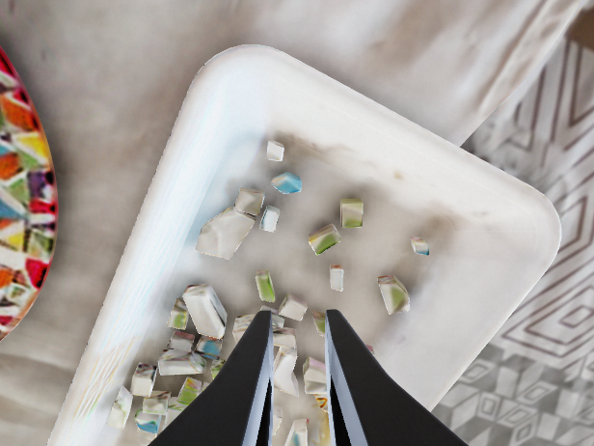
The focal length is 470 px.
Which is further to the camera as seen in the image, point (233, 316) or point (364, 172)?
point (233, 316)

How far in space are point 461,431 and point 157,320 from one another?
6.99 inches

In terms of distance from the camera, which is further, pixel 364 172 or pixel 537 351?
pixel 537 351

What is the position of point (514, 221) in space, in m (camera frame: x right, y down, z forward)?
(0.086, -0.001, 0.188)

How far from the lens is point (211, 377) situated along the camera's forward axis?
0.240 metres

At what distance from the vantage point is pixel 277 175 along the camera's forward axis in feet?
0.655

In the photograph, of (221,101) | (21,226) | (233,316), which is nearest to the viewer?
(221,101)

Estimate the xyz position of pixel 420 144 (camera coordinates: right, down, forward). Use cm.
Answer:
(4.4, -2.8, 17.0)

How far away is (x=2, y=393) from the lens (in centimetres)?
24.8

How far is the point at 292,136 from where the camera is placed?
0.189m

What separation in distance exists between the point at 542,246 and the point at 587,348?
9.8 cm

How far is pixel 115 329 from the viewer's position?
20.4 centimetres

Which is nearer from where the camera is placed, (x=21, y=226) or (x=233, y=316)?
(x=21, y=226)

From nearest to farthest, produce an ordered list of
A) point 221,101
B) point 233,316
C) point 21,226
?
point 221,101 < point 21,226 < point 233,316

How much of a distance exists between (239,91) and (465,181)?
0.296 ft

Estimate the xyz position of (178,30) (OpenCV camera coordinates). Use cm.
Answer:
(-4.6, -7.5, 18.4)

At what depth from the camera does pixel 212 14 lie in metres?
0.182

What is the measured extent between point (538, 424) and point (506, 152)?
0.162 metres

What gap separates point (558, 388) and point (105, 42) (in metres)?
0.276

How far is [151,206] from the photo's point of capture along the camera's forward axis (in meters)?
0.179

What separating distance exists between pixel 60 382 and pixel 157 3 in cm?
19.0

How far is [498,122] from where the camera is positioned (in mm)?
198

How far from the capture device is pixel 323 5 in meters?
0.178
